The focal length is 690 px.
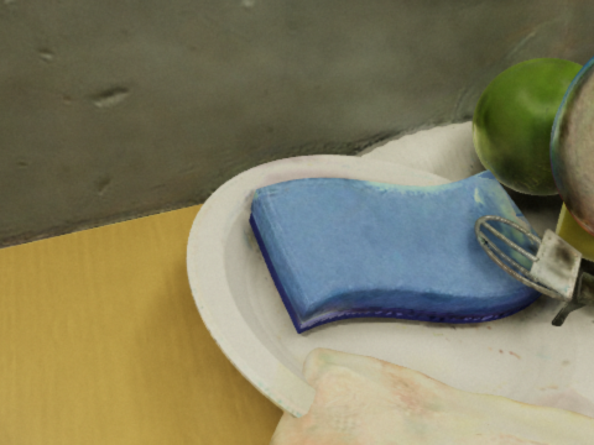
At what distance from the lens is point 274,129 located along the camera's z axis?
356mm

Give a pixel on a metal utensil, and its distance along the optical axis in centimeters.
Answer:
(555, 272), 27.5 centimeters

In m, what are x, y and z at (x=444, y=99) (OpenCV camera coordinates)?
(0.080, -0.067, 0.379)

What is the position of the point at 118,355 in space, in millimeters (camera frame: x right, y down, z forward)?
(-77, 58, 297)

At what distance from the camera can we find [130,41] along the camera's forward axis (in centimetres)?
30.1

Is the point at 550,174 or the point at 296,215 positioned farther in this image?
the point at 550,174

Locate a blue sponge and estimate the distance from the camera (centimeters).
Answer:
(380, 237), 28.3 centimeters

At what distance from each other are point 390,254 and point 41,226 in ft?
0.599

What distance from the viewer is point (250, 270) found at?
11.30 inches

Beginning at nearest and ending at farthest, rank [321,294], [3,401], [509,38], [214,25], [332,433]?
[332,433] < [321,294] < [3,401] < [214,25] < [509,38]

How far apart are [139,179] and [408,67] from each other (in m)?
0.149

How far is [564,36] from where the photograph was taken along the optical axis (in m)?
0.377

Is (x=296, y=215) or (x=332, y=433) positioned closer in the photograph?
(x=332, y=433)

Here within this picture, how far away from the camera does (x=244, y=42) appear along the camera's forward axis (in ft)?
1.046

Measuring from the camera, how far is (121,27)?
0.296 metres

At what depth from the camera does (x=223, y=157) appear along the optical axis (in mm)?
357

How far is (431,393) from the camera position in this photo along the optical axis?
0.239 meters

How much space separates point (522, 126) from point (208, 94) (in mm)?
145

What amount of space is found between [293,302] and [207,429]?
6.2cm
